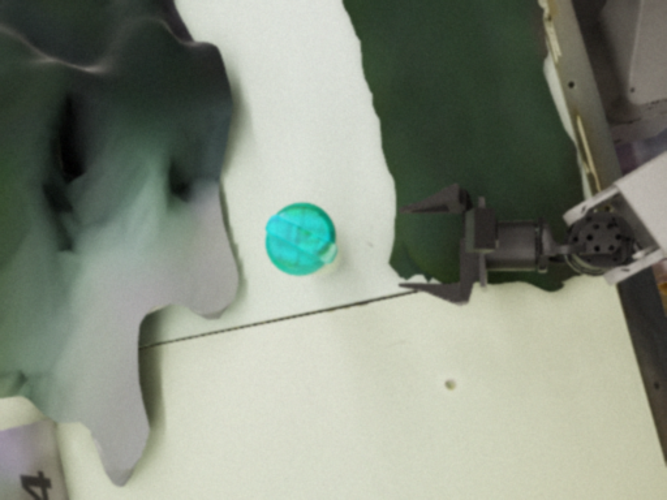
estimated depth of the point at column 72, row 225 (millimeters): 745
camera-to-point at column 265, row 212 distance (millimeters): 799
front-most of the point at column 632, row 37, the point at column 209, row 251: point at column 209, row 251
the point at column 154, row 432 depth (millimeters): 771
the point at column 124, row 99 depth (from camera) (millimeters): 754
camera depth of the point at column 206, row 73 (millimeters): 789
